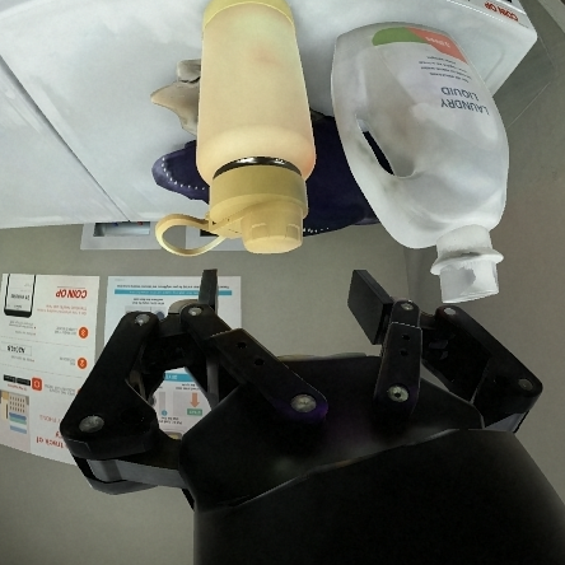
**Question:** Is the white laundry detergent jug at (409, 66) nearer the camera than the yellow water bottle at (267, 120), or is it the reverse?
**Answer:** yellow water bottle

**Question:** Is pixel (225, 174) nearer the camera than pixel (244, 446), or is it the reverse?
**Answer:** pixel (244, 446)

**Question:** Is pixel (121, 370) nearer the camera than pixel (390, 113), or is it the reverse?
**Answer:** pixel (121, 370)

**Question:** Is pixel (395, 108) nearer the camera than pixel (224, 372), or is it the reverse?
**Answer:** pixel (224, 372)

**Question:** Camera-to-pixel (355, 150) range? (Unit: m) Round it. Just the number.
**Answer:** 0.29

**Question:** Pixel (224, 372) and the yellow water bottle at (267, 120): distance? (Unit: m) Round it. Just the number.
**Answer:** 0.16

